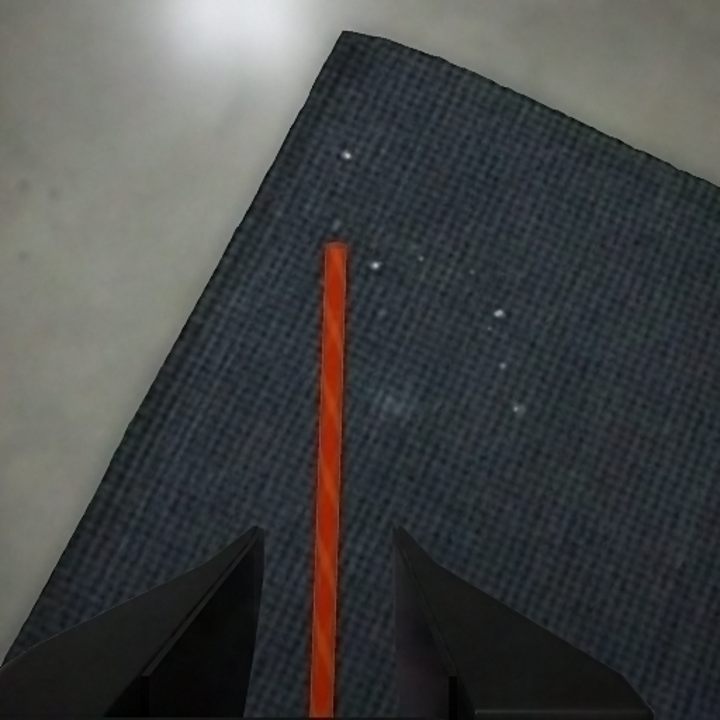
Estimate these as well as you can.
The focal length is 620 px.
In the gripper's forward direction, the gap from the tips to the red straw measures 0.084m.
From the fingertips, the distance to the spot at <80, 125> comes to 0.204m.
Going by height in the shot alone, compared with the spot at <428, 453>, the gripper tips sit lower.
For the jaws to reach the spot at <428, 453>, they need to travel 0.033m right, 0.011m up and 0.087m forward.
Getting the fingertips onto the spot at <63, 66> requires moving 0.114m left, 0.167m up and 0.106m forward.
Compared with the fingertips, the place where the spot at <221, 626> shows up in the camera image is lower.
